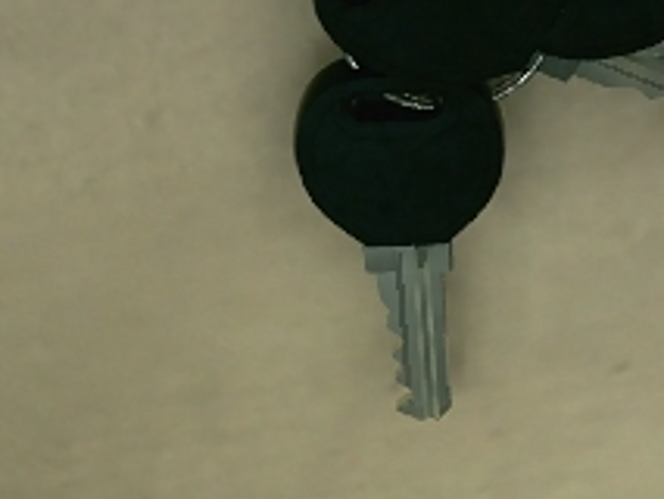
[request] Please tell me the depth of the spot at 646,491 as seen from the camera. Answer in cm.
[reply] In this image, the depth of the spot at 646,491 is roughly 22.8 centimetres.
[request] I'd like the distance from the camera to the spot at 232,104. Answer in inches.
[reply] The spot at 232,104 sits 7.3 inches from the camera.
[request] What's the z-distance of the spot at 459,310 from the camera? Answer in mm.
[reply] Along the camera's viewing axis, the spot at 459,310 is 206 millimetres out.
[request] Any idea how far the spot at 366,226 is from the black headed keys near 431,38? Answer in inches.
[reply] The real-world distance between the spot at 366,226 and the black headed keys near 431,38 is approximately 1.0 inches.
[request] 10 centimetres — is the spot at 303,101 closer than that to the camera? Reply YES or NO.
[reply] NO
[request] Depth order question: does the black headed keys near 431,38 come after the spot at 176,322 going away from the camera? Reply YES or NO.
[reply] NO
